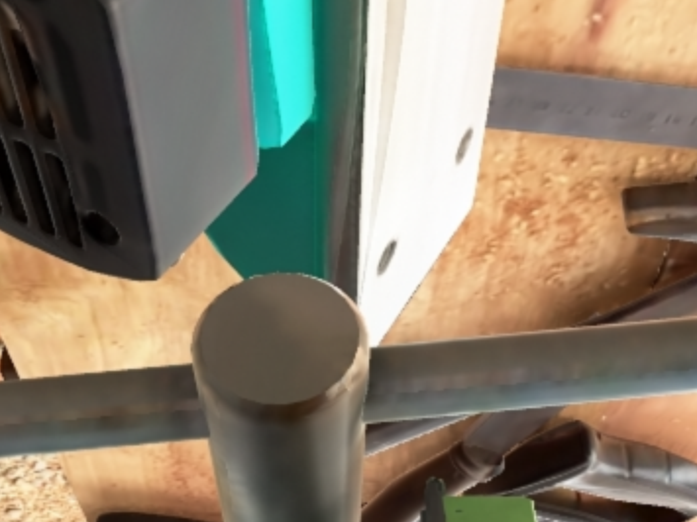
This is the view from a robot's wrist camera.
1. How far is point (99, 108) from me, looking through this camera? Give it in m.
Approximately 0.143 metres
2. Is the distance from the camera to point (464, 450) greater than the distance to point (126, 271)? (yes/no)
Yes
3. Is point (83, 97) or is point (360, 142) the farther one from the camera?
Point (360, 142)
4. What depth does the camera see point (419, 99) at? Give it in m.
Approximately 0.220 metres
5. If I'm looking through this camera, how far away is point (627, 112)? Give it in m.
Approximately 0.368 metres
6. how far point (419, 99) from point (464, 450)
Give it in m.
Approximately 0.361 metres
